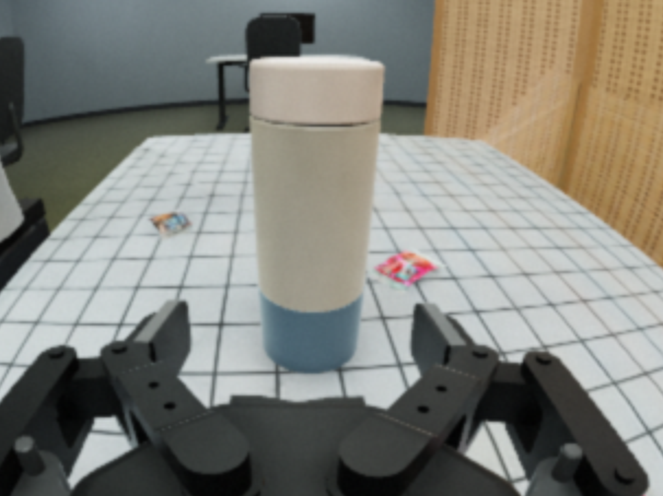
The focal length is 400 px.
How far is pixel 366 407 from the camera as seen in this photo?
0.084 m

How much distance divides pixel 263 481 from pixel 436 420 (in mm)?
34

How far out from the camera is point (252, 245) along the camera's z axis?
371 mm

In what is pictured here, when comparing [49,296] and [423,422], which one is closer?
[423,422]

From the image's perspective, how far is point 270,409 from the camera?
0.082 meters

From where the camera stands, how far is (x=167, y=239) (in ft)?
1.233

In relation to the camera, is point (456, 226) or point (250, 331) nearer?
point (250, 331)

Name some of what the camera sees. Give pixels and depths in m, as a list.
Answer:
- red wrapped candy (390,272): 0.330 m
- cream tumbler (309,221): 0.184 m

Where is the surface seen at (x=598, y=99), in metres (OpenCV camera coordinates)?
(0.622, -0.347, 0.756)

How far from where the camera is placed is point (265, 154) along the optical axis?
177mm

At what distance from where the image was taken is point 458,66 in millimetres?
1086

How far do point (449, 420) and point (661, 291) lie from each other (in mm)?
419

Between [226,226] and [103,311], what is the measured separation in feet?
0.538

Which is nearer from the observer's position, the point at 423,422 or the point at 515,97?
the point at 423,422

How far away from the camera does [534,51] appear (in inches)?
34.52

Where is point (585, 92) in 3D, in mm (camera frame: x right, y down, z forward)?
(614, -376, 795)

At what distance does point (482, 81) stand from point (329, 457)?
118.3 centimetres

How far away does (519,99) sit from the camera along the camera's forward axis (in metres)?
0.963
